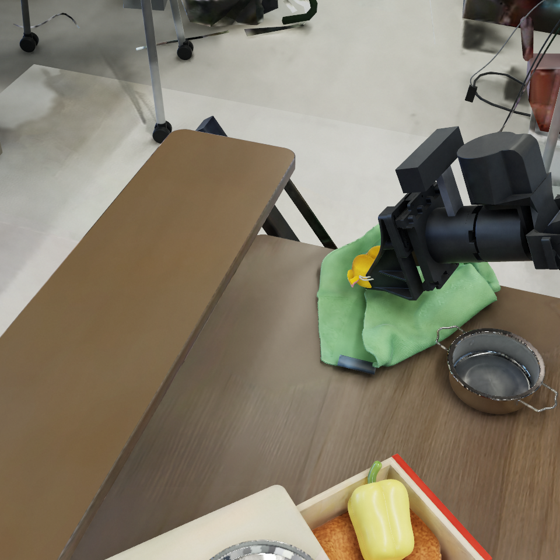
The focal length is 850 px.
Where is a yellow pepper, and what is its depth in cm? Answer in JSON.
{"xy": [370, 501], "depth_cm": 63.7}
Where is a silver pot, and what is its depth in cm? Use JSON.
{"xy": [489, 367], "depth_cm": 89.2}
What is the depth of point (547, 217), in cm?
78.1
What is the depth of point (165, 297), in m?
0.754
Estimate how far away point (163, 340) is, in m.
0.714
